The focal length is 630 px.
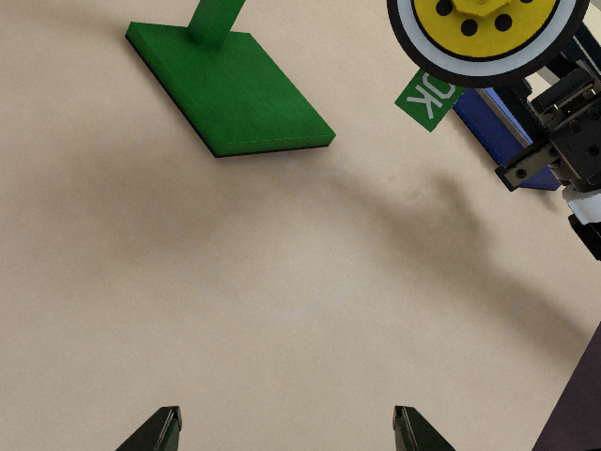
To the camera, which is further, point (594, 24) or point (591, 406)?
point (591, 406)

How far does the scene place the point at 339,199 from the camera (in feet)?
1.144

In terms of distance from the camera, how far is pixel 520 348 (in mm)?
341

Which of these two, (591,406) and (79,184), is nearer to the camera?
(79,184)

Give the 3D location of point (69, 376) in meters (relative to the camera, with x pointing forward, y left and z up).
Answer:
(0.199, 0.072, -0.047)

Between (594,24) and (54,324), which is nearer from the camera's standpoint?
(54,324)

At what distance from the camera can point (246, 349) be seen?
0.243m

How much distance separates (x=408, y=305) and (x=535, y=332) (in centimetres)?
9.4

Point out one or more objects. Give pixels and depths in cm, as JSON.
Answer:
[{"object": "green stand", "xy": [207, 82], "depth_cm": 34.0}]

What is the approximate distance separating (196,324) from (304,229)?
9.3 centimetres

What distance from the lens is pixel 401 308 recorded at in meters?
0.311

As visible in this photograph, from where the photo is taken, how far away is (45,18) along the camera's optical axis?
322 millimetres

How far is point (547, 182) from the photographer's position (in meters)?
0.507

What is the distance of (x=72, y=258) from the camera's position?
9.04 inches

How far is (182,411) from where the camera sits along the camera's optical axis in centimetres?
21.1

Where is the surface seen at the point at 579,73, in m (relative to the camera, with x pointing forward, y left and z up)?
(0.408, -0.180, 0.098)

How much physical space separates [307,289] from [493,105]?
11.45 inches

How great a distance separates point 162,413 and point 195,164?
20.0 centimetres
